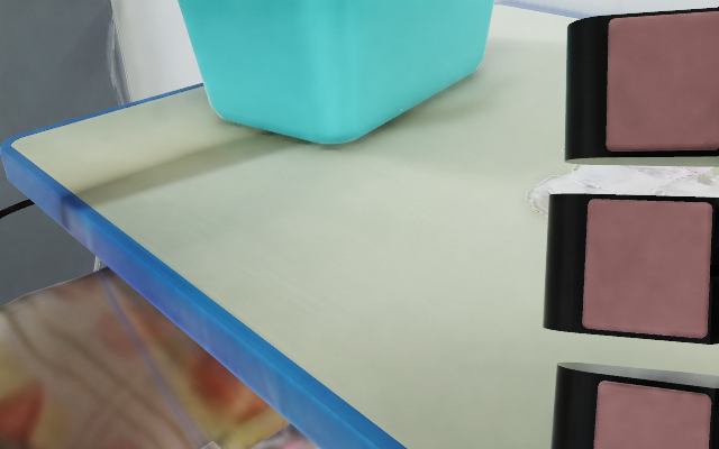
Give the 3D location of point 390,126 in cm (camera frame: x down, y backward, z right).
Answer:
(-5.7, -43.1, 1.8)

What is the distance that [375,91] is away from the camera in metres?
0.40

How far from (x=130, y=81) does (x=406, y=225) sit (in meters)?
1.16

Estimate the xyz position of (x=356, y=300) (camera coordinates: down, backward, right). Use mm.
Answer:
(28, -279, -1)

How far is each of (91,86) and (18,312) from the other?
1.11 m

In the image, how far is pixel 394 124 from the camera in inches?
17.06

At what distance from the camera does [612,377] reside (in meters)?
0.13

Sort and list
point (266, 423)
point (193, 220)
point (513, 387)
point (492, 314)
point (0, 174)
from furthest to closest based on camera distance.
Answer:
point (0, 174) > point (266, 423) > point (193, 220) > point (492, 314) > point (513, 387)

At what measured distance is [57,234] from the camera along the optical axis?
1406 millimetres

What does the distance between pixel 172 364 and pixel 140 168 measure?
4.10 inches

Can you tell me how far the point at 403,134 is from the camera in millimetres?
419

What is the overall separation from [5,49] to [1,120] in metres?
0.12

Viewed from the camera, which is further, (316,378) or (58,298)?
(58,298)

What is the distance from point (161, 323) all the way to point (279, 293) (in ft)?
0.42

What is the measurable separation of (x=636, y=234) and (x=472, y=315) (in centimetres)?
13.9

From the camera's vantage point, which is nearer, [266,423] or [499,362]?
[499,362]

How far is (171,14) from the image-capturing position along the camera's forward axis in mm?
1160

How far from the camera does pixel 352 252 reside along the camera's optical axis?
1.016ft

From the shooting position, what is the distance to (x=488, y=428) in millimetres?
219

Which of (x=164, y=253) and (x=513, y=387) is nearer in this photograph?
(x=513, y=387)

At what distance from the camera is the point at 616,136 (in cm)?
13.1

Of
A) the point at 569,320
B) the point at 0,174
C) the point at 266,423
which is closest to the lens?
the point at 569,320

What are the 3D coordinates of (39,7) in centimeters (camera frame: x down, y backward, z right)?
(-36.4, -124.7, -53.5)
